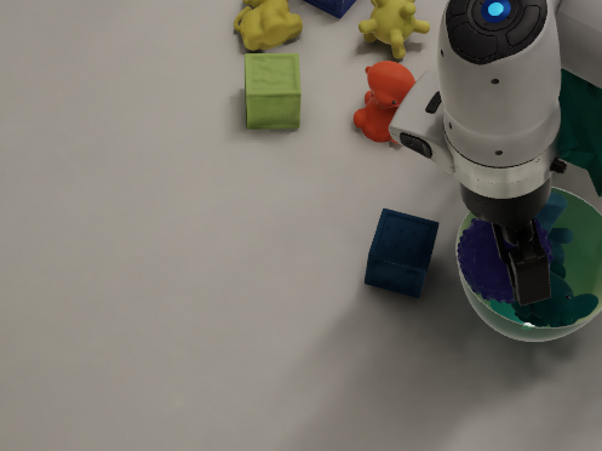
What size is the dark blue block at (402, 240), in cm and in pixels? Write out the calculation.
Real size ~ 7.5 cm
Edges: (390, 290), (410, 214)
Size in the image = sqrt((410 - 390)**2 + (290 - 214)**2) = 79 px
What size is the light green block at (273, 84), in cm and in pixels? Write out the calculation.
Real size ~ 7.5 cm
Edges: (273, 53), (273, 128)
Size in the image = 128 - 53 = 75 px
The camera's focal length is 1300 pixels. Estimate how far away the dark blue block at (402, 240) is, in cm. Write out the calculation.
Distance from the camera = focal length * real size / size in the image = 1300 * 7.5 / 79 = 123.4 cm
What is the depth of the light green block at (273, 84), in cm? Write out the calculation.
Distance from the camera = focal length * real size / size in the image = 1300 * 7.5 / 75 = 130.0 cm
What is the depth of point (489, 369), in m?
1.187
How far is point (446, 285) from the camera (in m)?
1.231
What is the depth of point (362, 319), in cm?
120.4
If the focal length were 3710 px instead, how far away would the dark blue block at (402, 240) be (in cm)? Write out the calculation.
Distance from the camera = focal length * real size / size in the image = 3710 * 7.5 / 79 = 352.2 cm
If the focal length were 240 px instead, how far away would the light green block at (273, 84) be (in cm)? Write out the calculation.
Distance from the camera = focal length * real size / size in the image = 240 * 7.5 / 75 = 24.0 cm
